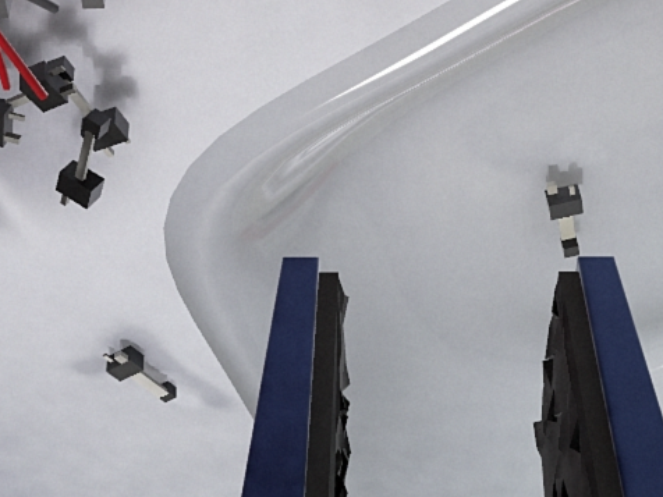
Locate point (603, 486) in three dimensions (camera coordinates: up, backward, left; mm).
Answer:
(-20, -103, -23)

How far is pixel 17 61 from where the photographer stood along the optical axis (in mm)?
167

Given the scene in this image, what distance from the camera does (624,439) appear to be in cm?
10.5

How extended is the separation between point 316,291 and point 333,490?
0.079 feet

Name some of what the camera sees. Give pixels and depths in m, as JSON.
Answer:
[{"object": "small electronic component", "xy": [126, 358], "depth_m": 0.238}]

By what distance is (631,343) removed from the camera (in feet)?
0.376

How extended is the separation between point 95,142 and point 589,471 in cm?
10.8

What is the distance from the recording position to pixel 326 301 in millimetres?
121

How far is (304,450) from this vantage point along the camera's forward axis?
10.6cm

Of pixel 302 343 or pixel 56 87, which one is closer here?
pixel 302 343

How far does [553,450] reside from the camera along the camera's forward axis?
127mm

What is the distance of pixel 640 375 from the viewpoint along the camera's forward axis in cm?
11.1

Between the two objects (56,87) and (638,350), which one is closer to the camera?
(638,350)

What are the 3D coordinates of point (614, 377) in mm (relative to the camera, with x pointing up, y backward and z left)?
(-12, -111, -26)

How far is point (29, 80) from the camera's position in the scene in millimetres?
170

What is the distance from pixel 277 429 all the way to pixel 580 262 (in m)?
0.037
